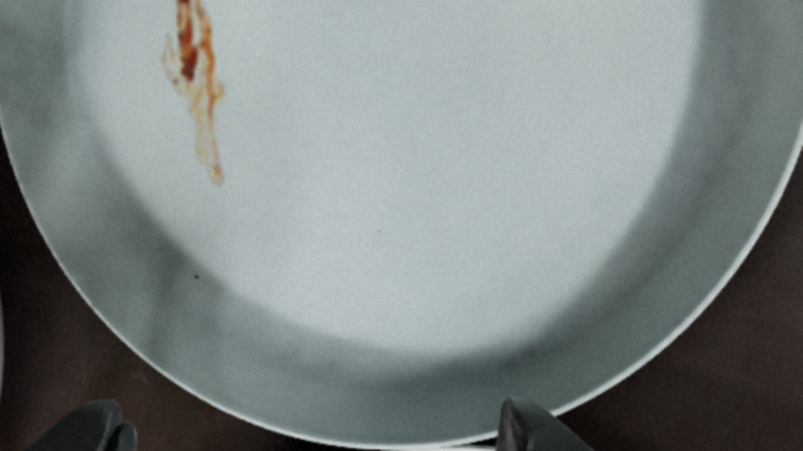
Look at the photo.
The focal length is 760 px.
point [457, 401] left-right offset from the fingertips (cm; positive means right):
+2.9
point [457, 401] distance along gripper axis (cm):
6.6
point [591, 269] L/R of the fingertips:
right
point [591, 269] along-axis offset from the gripper tips (cm):
7.7
